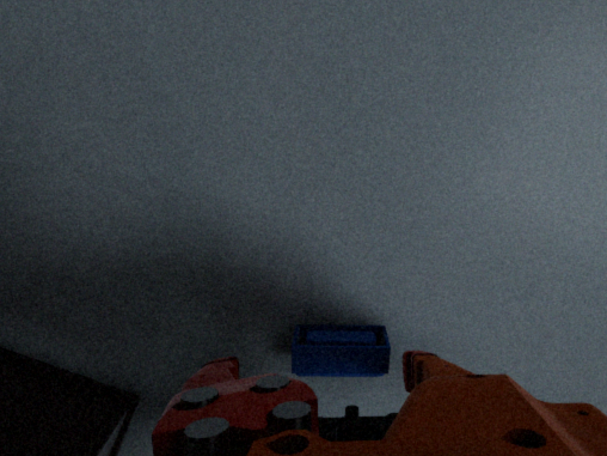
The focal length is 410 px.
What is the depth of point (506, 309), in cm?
15.1
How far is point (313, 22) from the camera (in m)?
0.122
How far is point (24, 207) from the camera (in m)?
0.130
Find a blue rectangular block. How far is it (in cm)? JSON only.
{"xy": [333, 351], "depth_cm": 13.3}
